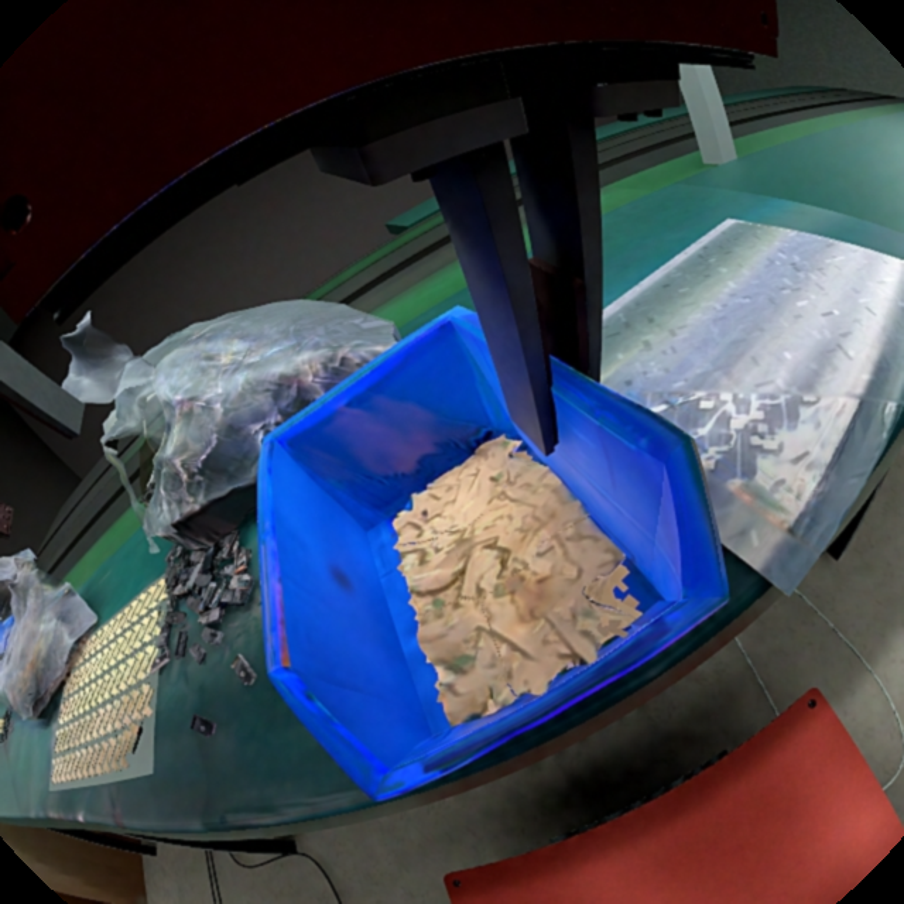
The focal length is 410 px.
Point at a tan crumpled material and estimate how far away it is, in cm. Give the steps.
Location: (485, 541)
Opposite edges: (458, 574), (521, 528)
Size in pixels = sqrt((521 - 458)^2 + (574 - 528)^2) = 78 px
Actual size: about 2.8 cm
Depth = focal length * actual size / size in pixels = 410 * 2.8 / 78 = 14.7 cm
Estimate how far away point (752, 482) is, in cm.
11.6
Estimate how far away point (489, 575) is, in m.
0.14
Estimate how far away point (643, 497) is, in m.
0.09
